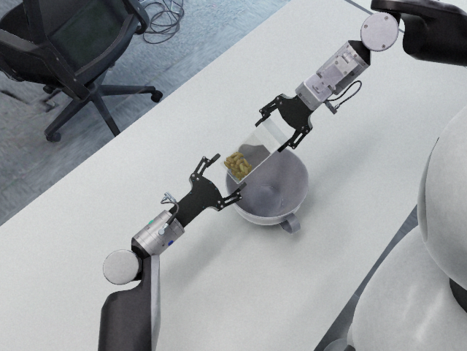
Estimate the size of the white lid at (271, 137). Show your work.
Real size ~ 5.7 cm
Edges: (259, 123), (280, 146)
Apparent size = sqrt((280 - 259)**2 + (146 - 123)**2) = 31 px
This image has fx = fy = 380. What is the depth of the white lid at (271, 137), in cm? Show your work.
Distance from the camera = focal length * real size / apparent size = 380 * 5.7 / 31 = 69.9 cm
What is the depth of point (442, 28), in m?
0.61
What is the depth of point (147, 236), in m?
0.67
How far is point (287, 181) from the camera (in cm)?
105.2
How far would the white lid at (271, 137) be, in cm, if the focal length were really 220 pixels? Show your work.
Distance from the camera = focal length * real size / apparent size = 220 * 5.7 / 31 = 40.5 cm
